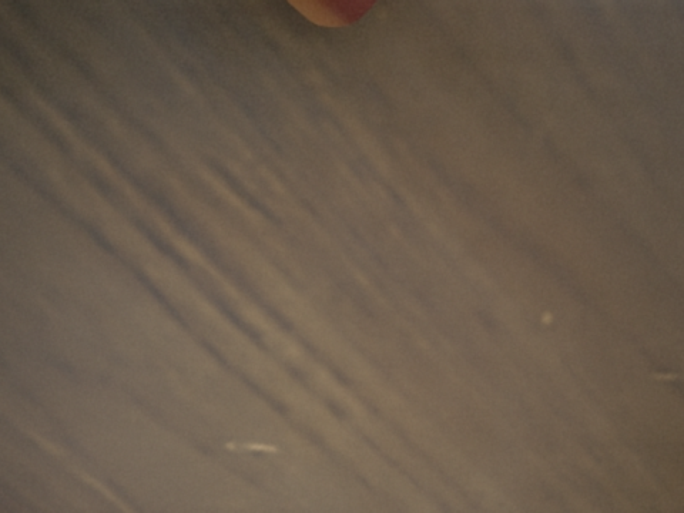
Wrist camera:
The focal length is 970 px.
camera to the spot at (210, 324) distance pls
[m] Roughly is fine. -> 0.16 m
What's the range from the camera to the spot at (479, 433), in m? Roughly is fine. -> 0.17 m
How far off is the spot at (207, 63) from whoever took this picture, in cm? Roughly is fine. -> 14 cm
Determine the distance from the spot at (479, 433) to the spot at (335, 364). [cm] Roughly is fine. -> 3 cm
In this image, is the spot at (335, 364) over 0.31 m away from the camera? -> No
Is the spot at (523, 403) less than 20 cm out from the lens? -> Yes
